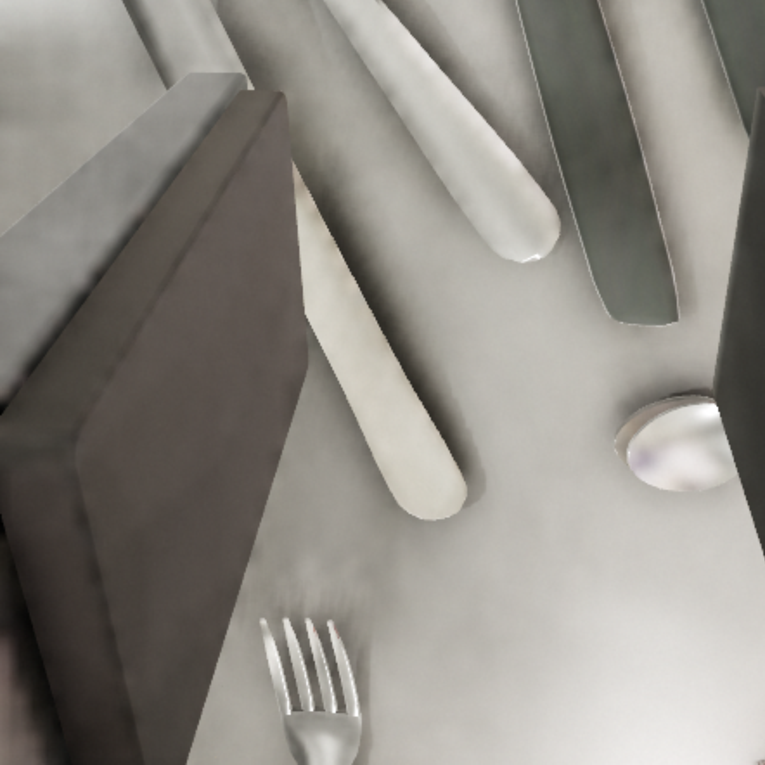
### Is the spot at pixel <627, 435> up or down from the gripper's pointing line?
To aim directly at the spot at pixel <627, 435>, the end effector must shift, in its own frame, down.

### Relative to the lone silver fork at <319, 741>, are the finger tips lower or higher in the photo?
In the photo, the finger tips appear higher than the lone silver fork at <319, 741>.

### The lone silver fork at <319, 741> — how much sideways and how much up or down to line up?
Roughly 4.8 centimetres to the left and 22.4 centimetres down.

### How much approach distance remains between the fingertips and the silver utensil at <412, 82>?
It's 13.3 centimetres.

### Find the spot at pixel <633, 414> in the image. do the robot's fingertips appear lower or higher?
In the image, the robot's fingertips appear higher than the spot at pixel <633, 414>.

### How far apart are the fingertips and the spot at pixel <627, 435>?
That's about 17.5 centimetres.

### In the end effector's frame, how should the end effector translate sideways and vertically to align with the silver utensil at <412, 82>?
The alignment correction needed for the silver utensil at <412, 82> in the tool frame is 1.8 centimetres to the left and 2.9 centimetres down.

